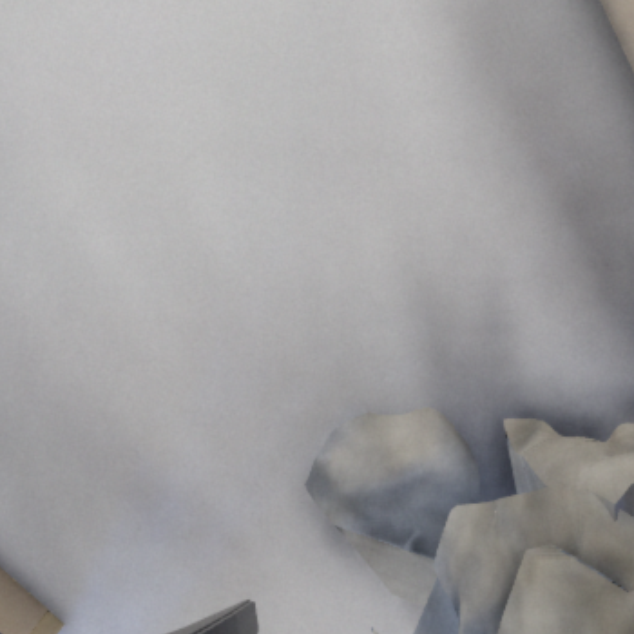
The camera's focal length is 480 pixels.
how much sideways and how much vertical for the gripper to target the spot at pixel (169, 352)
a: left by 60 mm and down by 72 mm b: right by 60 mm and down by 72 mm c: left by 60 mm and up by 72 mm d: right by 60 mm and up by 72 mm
c

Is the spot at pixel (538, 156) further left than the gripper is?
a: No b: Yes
a

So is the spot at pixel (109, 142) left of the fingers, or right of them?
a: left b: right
a

